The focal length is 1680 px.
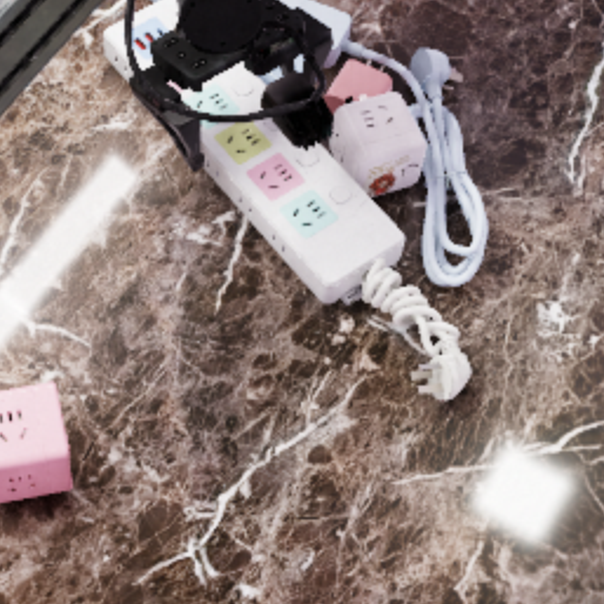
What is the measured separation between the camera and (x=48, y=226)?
1292 millimetres

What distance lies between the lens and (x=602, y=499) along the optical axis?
1210 millimetres

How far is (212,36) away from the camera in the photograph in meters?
1.119

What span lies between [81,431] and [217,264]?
0.174 metres

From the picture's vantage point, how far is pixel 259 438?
3.984 ft

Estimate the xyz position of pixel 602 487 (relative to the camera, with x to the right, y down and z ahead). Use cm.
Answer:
(21.6, 13.3, 121.5)

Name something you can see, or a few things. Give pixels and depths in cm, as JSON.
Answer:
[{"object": "blue power strip", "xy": [435, 71], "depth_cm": 135.8}, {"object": "pink cube plug", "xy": [31, 414], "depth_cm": 114.3}, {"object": "white cube plug", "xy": [391, 142], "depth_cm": 128.6}, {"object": "white power strip", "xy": [327, 224], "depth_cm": 127.6}]

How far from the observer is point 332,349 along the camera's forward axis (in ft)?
4.122

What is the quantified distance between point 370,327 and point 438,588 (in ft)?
0.688

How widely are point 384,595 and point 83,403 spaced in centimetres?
25.7

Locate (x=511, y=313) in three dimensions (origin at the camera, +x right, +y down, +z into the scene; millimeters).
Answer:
(159, 9, 1284)

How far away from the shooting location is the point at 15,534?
116.2 cm

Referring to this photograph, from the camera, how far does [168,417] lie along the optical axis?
3.993 feet

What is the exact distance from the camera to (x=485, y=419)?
48.66 inches
